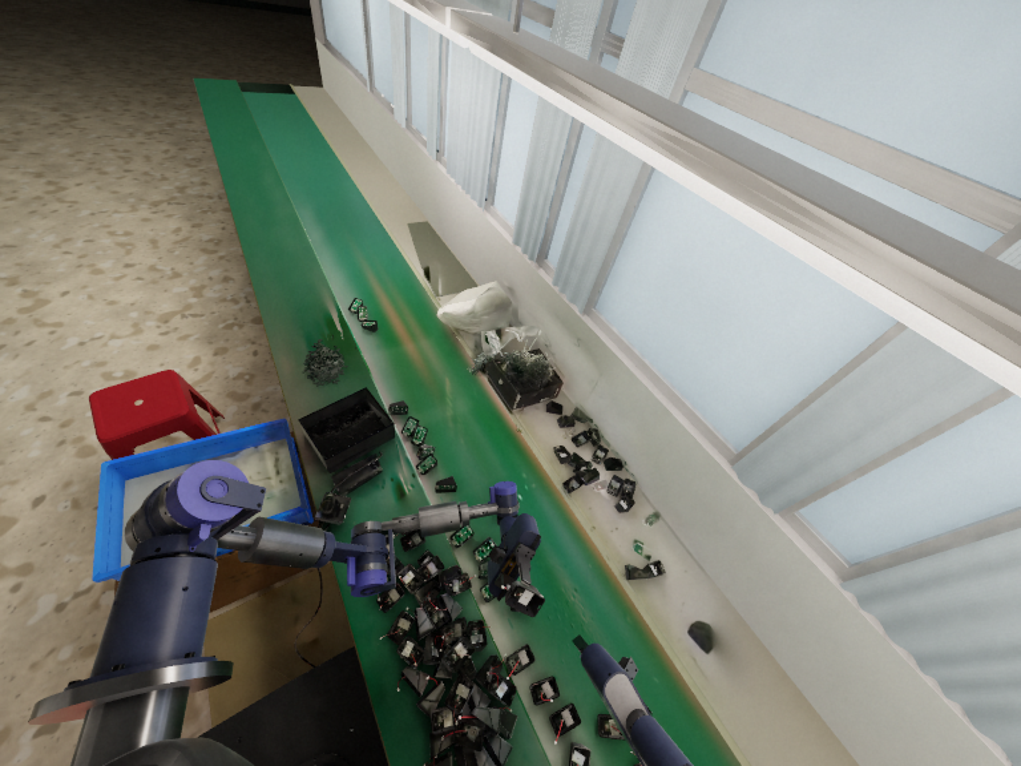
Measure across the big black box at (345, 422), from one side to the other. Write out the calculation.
Real size: about 19.5 cm
Edge pixels: (334, 403), (363, 454)
Size in the image = sqrt((363 - 334)^2 + (454 - 403)^2) = 59 px
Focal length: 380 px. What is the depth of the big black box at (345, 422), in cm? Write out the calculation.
Depth = focal length * real size / size in the image = 380 * 19.5 / 59 = 125.6 cm
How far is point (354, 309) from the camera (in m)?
1.649
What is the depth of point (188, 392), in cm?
165.5
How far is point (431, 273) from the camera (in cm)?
194.6
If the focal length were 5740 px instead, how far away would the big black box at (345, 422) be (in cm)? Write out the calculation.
Depth = focal length * real size / size in the image = 5740 * 19.5 / 59 = 1897.1 cm
